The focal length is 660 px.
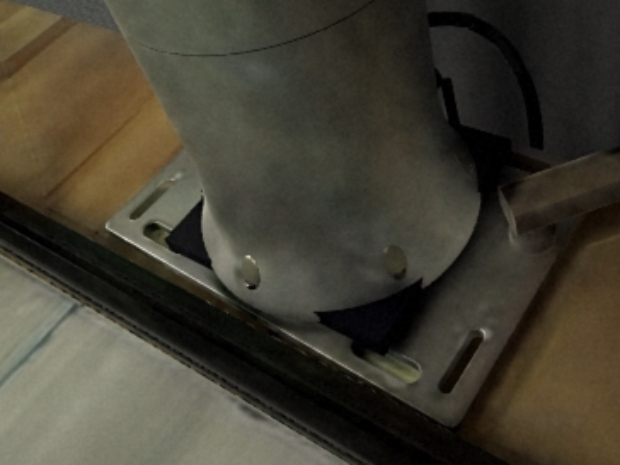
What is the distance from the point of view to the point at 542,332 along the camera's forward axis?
0.23 metres

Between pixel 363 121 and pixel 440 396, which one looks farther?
pixel 440 396

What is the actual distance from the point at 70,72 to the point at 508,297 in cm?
30.6

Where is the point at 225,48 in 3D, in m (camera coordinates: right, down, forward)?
(-0.021, -0.048, 0.171)

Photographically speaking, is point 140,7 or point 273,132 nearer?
point 140,7

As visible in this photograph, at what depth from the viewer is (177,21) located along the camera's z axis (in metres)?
0.17

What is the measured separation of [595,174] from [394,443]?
116mm

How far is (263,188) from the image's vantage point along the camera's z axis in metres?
0.21

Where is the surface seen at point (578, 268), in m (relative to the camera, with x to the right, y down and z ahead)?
(0.103, 0.014, 0.246)

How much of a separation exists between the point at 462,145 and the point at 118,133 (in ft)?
0.63

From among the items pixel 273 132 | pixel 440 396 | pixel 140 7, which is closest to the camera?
pixel 140 7

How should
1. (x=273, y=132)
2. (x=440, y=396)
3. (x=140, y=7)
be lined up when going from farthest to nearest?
(x=440, y=396), (x=273, y=132), (x=140, y=7)

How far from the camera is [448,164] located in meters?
0.25

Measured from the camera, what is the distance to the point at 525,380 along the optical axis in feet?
0.74

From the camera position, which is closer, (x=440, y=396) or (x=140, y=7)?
(x=140, y=7)

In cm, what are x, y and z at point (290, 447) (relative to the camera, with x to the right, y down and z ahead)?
(-0.6, 7.3, 23.1)

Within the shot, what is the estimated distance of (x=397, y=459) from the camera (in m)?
0.20

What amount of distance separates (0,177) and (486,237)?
258 mm

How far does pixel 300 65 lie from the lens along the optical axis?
17.6cm

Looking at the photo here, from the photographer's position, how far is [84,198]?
0.34m

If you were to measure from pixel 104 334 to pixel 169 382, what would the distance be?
40mm

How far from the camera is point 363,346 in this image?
0.801 ft

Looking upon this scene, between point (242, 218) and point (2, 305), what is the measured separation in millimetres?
135
